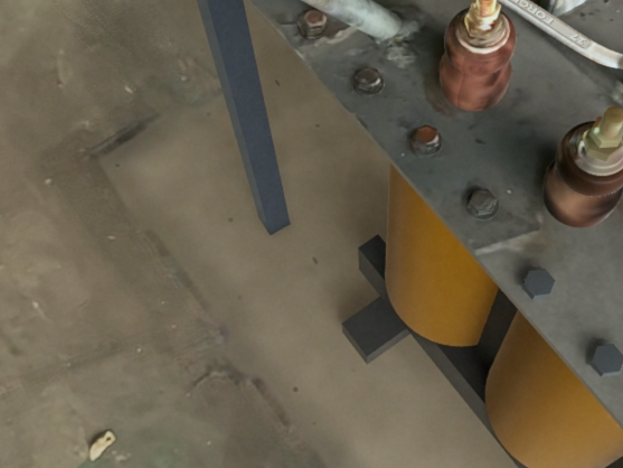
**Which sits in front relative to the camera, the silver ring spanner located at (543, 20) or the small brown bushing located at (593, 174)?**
The small brown bushing

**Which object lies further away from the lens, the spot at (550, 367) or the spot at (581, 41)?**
The spot at (550, 367)

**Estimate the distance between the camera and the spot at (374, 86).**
61 cm

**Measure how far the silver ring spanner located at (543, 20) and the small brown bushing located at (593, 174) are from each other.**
16 cm

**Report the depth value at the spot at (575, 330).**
53 cm

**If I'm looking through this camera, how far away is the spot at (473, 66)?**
56 cm

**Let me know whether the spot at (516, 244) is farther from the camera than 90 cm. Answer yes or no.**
No

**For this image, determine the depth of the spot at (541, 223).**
57 cm

